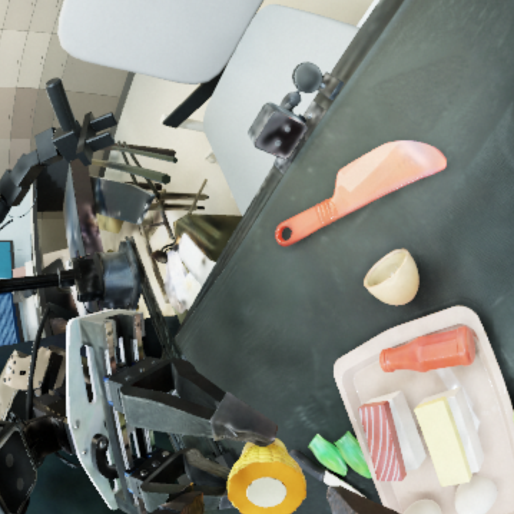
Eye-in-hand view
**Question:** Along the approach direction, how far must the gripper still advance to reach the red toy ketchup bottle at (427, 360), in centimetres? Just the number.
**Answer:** 8.0

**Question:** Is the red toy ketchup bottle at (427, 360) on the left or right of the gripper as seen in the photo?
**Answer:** right

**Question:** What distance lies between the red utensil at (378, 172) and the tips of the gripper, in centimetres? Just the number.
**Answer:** 24.8

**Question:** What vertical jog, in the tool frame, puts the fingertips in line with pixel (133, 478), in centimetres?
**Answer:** down: 2.6

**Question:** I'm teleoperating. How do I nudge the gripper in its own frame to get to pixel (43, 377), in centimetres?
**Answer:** left: 16.0, then up: 2.8, then forward: 6.9

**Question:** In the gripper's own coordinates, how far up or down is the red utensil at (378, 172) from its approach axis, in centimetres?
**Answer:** up: 19.2

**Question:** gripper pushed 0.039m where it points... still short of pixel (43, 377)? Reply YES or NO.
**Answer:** YES

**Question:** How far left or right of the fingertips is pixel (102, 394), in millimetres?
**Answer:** left: 94

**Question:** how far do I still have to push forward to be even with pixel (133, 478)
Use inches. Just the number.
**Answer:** 1.7

